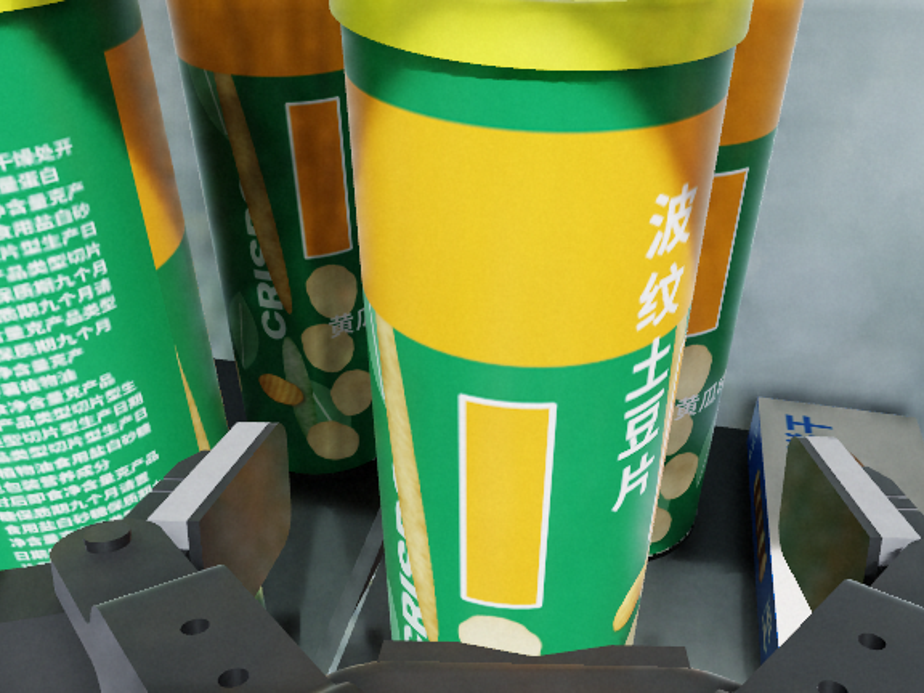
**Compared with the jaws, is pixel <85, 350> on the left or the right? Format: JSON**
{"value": "left"}

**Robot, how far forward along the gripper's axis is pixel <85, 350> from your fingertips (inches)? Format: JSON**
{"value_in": 0.5}

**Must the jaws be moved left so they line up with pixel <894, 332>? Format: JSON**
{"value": false}

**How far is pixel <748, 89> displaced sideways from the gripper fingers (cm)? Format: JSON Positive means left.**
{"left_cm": -5.7}

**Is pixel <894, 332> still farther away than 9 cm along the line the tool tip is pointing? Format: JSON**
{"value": true}

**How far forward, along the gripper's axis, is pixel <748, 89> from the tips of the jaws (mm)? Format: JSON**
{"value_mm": 103}

